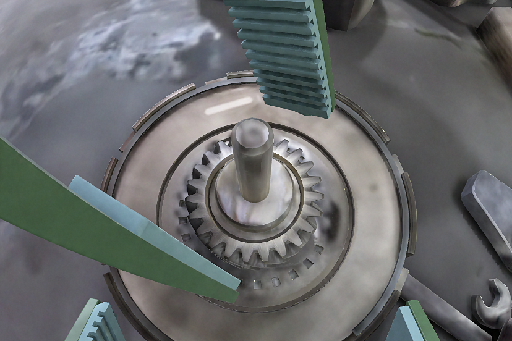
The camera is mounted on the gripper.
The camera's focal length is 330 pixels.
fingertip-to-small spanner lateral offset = 11 centimetres right
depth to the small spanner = 12 centimetres
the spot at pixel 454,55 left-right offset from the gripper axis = 14 centimetres right
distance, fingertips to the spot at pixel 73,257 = 11 centimetres
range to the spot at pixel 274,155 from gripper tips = 6 centimetres
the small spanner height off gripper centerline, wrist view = 3 centimetres down
